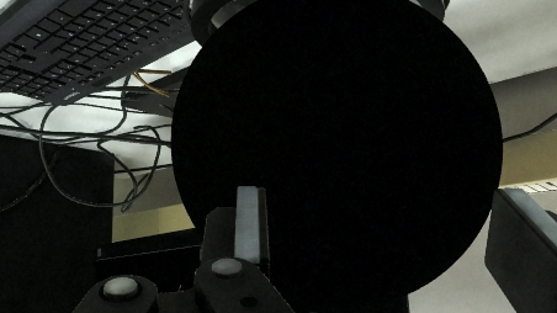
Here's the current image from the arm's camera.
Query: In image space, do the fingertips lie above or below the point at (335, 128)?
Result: below
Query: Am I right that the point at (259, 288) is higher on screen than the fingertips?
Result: no
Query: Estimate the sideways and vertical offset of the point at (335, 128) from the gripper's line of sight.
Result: 0.2 cm left, then 0.1 cm up
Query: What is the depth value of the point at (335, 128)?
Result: 23.0 cm
